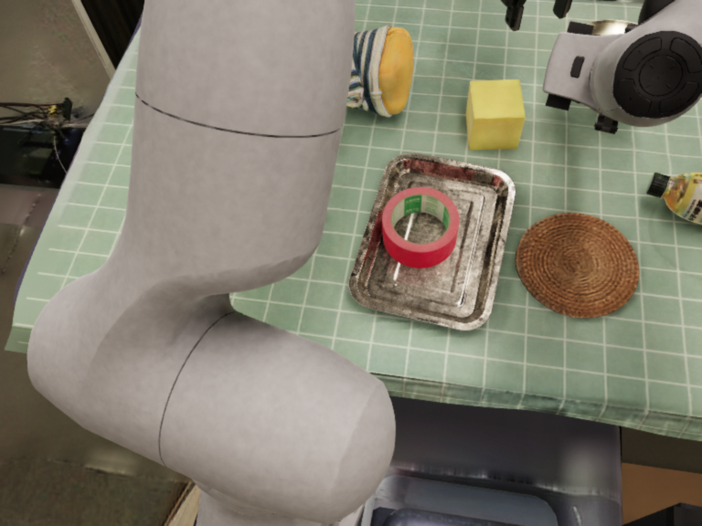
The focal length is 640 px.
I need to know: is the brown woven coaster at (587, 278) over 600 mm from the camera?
Yes
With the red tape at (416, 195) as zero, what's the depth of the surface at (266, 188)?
-547 mm
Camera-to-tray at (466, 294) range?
831 mm
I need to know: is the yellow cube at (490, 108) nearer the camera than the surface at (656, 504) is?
Yes
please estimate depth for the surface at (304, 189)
326 mm
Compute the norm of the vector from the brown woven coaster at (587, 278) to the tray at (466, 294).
158 mm
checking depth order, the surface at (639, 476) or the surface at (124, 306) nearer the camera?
The surface at (124, 306)
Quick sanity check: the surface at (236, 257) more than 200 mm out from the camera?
Yes
